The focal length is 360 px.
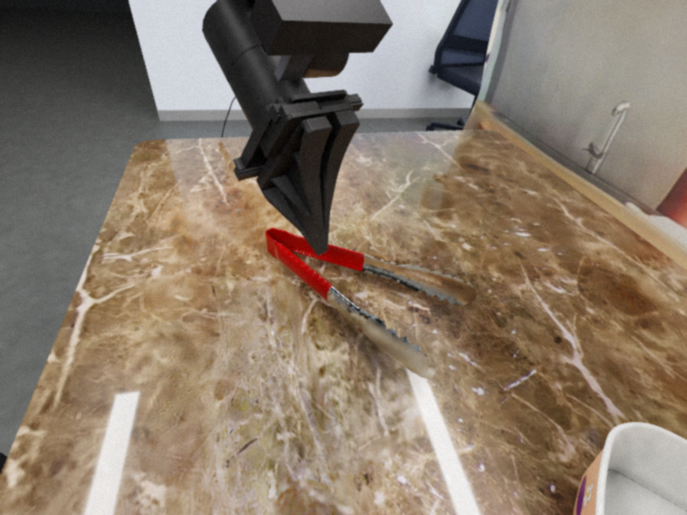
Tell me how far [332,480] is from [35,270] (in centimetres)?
161.7

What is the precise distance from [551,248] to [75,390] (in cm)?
53.0

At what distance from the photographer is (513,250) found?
1.505 feet

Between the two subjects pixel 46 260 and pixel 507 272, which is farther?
pixel 46 260

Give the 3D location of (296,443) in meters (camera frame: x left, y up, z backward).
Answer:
(0.035, -0.138, -0.265)

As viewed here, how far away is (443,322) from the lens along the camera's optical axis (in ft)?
1.188

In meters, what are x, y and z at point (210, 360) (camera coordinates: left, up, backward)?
(0.115, -0.089, -0.311)

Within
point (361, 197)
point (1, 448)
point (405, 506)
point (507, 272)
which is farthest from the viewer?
point (1, 448)

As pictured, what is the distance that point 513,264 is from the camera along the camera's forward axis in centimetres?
43.9

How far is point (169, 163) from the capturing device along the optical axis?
0.565m

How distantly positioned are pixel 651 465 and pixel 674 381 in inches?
4.91

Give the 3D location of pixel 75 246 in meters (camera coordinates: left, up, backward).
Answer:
(1.104, 0.046, -1.482)

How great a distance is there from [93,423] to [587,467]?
14.48 inches

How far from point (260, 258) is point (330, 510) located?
0.257 m

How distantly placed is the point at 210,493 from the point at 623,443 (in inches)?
11.09

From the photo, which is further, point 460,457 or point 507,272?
point 507,272

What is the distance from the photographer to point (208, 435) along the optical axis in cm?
26.5

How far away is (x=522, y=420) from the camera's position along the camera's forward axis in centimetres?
29.1

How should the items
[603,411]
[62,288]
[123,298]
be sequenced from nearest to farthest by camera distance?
[603,411] < [123,298] < [62,288]

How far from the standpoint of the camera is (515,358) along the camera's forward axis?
33.5 centimetres

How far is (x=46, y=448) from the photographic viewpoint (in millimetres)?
251

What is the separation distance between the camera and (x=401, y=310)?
0.370 m

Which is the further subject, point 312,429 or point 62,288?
point 62,288
